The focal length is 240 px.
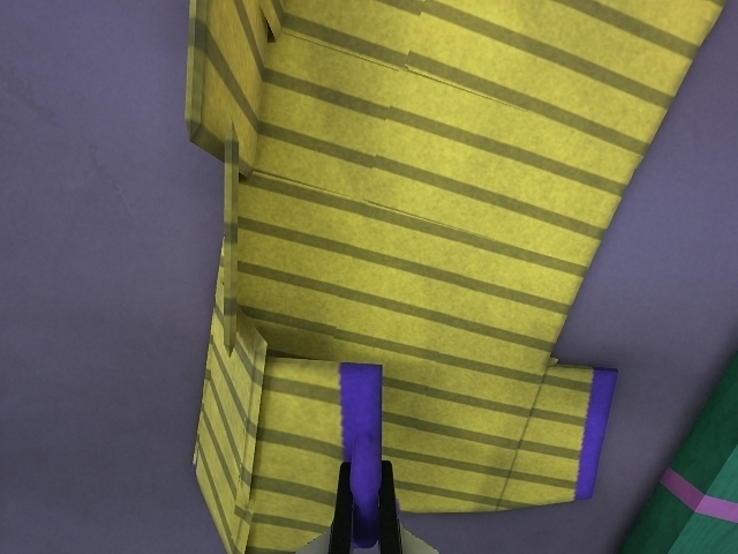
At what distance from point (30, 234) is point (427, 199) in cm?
25.1

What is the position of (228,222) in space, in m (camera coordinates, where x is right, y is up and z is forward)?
(-0.047, 0.019, 0.081)

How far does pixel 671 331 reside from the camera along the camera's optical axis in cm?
16.2

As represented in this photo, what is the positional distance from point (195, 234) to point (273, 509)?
6.20 inches

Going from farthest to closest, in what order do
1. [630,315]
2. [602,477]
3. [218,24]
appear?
[602,477], [630,315], [218,24]

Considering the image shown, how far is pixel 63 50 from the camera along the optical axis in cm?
13.6

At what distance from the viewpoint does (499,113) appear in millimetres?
135

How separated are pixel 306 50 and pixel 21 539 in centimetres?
42.2

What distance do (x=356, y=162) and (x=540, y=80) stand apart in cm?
10.9

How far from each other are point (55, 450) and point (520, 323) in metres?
0.349

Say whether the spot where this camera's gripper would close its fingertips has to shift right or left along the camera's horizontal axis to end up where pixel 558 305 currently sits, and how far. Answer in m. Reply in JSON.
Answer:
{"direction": "right", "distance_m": 0.122}

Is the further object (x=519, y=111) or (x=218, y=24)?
(x=519, y=111)

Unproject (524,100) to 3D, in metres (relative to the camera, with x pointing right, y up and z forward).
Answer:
(0.086, 0.098, 0.134)

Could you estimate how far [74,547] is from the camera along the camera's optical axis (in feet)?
0.643

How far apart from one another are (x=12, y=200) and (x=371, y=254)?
0.742 ft

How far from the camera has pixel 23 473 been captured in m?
0.184

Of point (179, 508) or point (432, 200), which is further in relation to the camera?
point (179, 508)

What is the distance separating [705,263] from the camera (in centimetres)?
15.4

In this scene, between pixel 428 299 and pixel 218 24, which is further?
pixel 428 299

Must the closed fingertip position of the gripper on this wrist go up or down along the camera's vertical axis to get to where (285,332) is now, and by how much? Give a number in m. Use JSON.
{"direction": "up", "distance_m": 0.051}

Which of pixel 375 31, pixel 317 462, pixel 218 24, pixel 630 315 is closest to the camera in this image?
pixel 218 24

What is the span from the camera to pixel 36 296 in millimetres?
160

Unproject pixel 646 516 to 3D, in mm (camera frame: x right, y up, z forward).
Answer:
(210, -182, 183)

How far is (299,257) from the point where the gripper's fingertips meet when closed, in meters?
0.117

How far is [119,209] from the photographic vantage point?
150mm

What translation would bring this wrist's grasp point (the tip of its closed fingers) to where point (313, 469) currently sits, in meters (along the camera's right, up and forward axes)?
(-0.024, 0.002, 0.003)

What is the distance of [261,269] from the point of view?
151 millimetres
